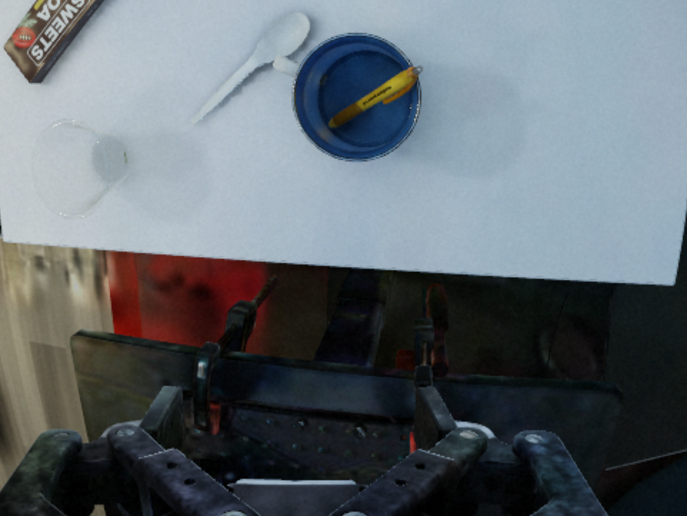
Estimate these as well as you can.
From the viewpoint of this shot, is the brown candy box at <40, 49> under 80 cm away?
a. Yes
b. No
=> a
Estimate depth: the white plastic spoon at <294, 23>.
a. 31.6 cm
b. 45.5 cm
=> b
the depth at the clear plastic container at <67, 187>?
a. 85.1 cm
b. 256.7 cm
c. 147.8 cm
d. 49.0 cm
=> d
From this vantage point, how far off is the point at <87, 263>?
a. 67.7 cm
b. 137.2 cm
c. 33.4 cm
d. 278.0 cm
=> b
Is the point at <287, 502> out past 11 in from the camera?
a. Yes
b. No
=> b
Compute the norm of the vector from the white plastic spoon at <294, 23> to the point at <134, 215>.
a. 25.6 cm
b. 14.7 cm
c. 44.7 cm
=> a
